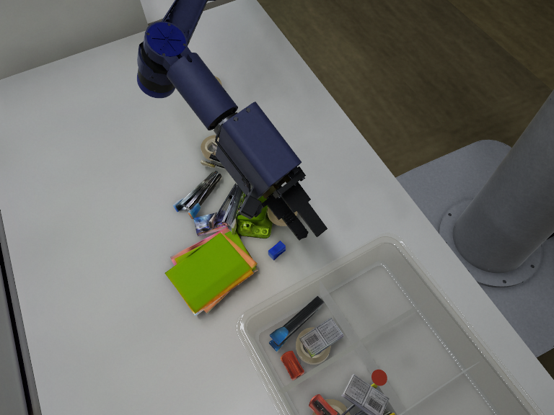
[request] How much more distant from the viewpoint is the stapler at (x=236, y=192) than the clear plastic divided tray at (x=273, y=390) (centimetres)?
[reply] 19.6
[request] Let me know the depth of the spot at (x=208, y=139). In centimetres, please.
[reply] 76.4
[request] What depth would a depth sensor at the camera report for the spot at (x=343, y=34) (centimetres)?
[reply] 201.5
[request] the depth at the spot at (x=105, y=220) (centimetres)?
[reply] 70.3
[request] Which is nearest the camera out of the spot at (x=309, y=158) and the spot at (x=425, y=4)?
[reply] spot at (x=309, y=158)
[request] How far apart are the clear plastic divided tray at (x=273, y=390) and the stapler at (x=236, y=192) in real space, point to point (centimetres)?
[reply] 31.7
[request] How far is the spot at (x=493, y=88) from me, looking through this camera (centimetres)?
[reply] 181.3
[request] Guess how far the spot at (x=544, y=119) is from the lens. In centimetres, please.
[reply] 72.1
